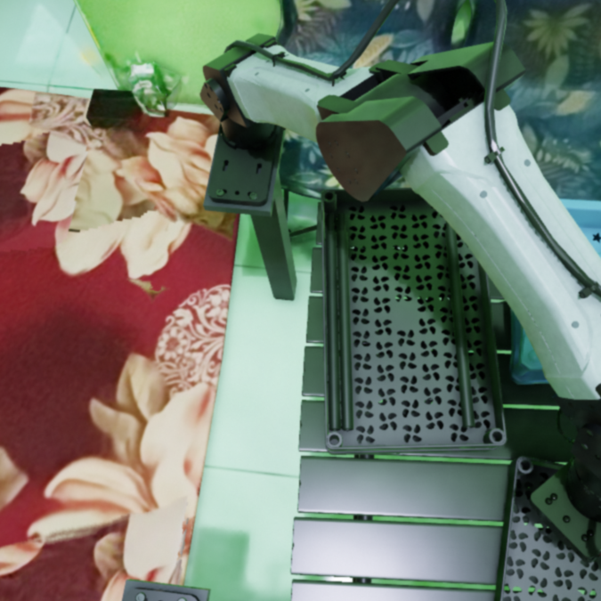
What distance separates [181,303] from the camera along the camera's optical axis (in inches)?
47.79

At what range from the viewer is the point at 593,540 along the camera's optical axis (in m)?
0.465

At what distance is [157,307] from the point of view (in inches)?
47.77

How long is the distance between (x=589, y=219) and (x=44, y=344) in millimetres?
1006

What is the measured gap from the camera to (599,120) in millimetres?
1083

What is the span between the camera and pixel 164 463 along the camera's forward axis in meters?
1.100

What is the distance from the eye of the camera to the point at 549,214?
0.341 metres

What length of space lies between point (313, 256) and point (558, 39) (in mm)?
685

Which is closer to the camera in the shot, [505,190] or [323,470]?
[505,190]

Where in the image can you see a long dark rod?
(467, 420)

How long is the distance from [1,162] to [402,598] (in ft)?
4.084

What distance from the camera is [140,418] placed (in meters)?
1.134

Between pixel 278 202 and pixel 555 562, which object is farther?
pixel 278 202

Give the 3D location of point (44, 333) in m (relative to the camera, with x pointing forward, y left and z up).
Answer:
(1.207, 0.505, -0.066)

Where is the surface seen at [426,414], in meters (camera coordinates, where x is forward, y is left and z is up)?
(0.613, -0.131, -0.118)

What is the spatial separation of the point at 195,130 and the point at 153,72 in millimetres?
142

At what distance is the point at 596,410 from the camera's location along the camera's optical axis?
34.6 cm

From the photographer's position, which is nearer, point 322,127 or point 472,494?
point 322,127
